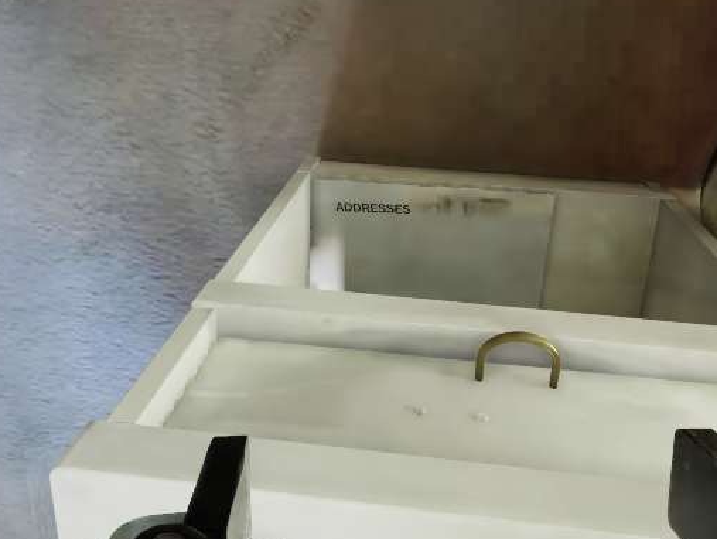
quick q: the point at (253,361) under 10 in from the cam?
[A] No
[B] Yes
A

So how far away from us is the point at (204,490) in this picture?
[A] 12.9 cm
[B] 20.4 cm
A

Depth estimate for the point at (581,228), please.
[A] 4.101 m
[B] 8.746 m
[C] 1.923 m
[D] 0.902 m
D

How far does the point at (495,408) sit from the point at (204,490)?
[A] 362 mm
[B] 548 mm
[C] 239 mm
A

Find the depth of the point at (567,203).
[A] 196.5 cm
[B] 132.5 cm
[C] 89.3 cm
C

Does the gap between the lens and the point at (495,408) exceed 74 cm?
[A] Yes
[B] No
B

